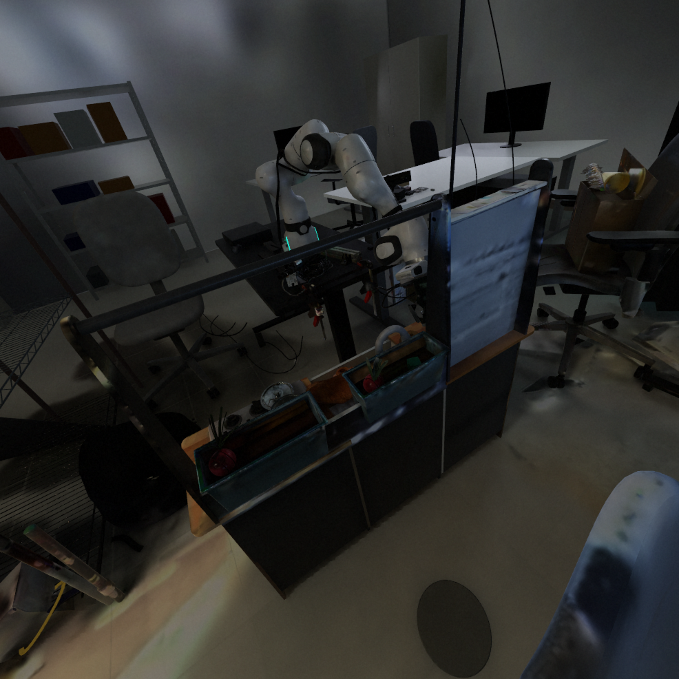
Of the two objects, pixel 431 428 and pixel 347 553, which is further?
pixel 347 553

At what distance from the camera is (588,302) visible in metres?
1.967

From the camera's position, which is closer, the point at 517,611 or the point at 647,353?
the point at 517,611

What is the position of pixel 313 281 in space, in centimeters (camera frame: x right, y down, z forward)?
(-10.7, -25.3, 125.0)

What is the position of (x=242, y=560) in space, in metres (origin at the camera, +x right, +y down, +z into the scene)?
(-0.349, 0.780, 1.178)

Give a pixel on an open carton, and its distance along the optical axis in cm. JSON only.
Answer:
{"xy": [621, 207], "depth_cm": 111.6}

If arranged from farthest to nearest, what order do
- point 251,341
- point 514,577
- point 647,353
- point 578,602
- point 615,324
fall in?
point 251,341, point 615,324, point 647,353, point 514,577, point 578,602

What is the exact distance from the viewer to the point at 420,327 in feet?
3.690

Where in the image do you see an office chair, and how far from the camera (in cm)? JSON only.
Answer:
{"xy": [604, 653], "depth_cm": 16.9}

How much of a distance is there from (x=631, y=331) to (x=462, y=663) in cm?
181.0

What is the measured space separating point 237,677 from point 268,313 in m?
2.015

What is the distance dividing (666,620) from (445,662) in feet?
3.148

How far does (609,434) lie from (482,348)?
813 mm

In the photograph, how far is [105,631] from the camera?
109.4cm

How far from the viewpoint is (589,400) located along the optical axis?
1422 millimetres

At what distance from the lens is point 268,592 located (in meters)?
1.091

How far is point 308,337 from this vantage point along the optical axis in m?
2.190

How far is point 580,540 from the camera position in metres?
1.040

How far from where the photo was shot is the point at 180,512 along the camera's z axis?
1.363 metres
